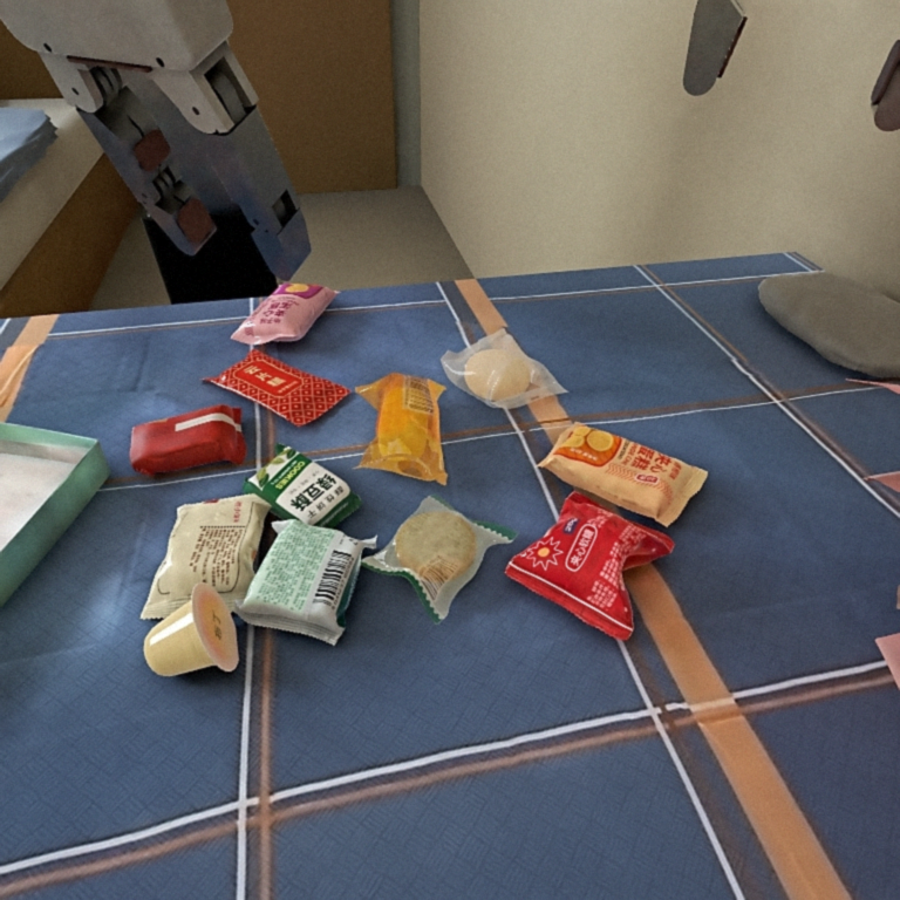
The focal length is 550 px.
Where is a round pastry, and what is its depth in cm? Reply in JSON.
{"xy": [443, 546], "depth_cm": 33.8}
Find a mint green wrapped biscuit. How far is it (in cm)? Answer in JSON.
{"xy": [307, 586], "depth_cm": 30.9}
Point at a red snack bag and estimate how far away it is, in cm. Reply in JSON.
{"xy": [585, 575], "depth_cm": 31.1}
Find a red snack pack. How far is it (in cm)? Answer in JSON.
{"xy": [182, 431], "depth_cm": 41.1}
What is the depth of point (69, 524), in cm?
36.9
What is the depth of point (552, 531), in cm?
33.2
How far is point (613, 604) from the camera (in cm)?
30.6
